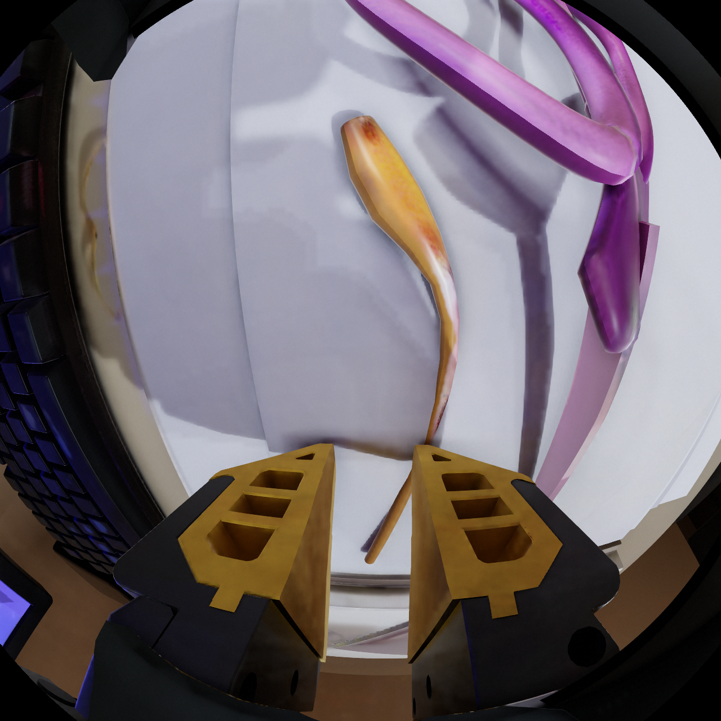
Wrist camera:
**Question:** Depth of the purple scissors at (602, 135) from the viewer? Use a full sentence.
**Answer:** Along the camera's viewing axis, the purple scissors at (602, 135) is 23 millimetres out.

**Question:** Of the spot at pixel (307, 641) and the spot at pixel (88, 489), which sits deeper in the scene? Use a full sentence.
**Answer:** As for the spot at pixel (307, 641) and the spot at pixel (88, 489), the farther away is the spot at pixel (88, 489).

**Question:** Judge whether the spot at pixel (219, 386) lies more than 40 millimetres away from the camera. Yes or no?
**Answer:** Yes

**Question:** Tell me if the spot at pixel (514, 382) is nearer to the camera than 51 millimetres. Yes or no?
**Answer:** No

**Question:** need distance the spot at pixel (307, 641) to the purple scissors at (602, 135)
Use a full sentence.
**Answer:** As the crow flies, the spot at pixel (307, 641) to the purple scissors at (602, 135) is 93 millimetres.

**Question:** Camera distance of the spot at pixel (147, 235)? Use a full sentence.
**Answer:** The spot at pixel (147, 235) sits 71 millimetres from the camera.

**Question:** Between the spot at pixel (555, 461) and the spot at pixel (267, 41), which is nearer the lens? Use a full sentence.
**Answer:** Of the two, the spot at pixel (267, 41) and the spot at pixel (555, 461), the one nearest the camera is the spot at pixel (267, 41).

